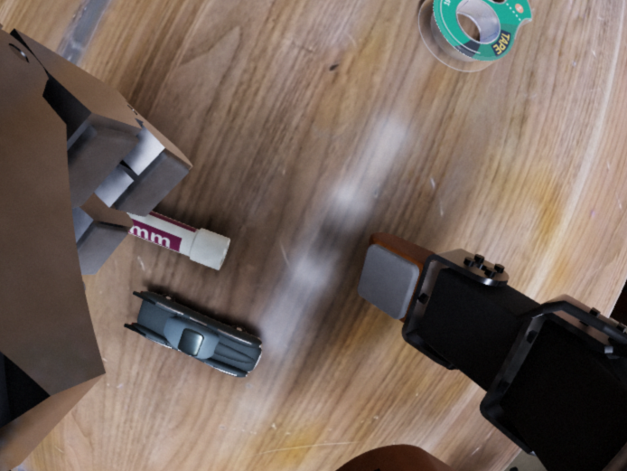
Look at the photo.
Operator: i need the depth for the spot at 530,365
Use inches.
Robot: 3.4 inches.
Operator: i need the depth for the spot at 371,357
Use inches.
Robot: 8.7 inches.
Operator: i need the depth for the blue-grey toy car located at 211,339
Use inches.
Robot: 7.7 inches.
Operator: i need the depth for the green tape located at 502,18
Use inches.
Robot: 6.3 inches.
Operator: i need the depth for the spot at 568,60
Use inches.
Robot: 7.5 inches.
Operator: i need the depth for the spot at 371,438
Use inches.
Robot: 9.2 inches.
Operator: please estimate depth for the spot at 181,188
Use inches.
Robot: 7.6 inches.
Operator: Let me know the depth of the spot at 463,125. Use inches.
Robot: 7.7 inches.
